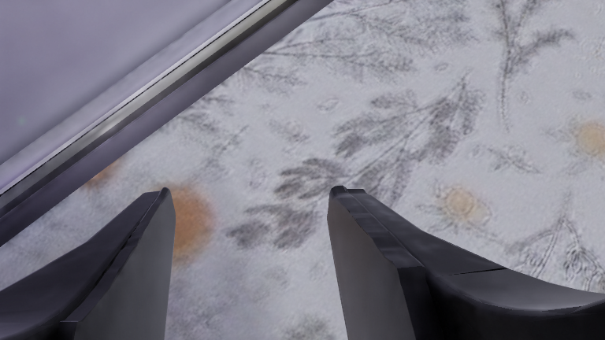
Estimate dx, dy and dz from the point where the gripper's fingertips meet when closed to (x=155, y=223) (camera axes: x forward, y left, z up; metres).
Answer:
(-0.019, 0.017, -0.007)

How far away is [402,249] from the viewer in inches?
3.99

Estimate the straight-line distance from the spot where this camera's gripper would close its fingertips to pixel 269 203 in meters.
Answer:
0.086

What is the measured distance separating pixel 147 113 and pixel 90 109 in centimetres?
2.4

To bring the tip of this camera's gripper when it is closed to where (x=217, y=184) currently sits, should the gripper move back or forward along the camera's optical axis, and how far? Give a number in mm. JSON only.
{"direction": "forward", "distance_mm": 88}

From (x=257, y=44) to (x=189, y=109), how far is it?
48 millimetres

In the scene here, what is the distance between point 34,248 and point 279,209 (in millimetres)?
89

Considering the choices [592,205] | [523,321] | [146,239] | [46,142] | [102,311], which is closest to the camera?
[523,321]

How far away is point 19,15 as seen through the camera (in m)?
0.199

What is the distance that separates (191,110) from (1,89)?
0.067 m

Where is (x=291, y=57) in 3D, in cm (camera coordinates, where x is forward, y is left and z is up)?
(24.6, 0.5, 4.4)

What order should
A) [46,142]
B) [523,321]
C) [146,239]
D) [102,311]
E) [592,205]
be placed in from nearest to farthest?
1. [523,321]
2. [102,311]
3. [146,239]
4. [592,205]
5. [46,142]

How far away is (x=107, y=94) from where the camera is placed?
0.857 ft

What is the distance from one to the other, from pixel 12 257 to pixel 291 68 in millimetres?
125

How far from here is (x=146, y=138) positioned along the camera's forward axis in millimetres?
237

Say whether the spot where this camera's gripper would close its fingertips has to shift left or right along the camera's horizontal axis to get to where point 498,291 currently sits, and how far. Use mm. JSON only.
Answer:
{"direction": "right", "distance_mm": 37}

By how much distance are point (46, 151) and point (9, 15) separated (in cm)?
7.2

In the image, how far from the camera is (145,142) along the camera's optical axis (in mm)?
236

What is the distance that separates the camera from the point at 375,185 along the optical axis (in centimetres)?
23.1

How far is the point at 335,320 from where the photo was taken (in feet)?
0.713

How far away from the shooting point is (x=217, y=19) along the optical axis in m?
0.271

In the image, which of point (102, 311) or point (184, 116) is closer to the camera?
point (102, 311)

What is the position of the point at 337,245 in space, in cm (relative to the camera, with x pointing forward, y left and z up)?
(14.2, -0.8, -1.7)

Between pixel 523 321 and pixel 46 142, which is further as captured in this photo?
pixel 46 142

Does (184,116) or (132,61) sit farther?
(132,61)

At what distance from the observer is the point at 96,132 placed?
0.264 m

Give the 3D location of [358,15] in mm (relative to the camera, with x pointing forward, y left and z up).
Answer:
(251, -22, 62)
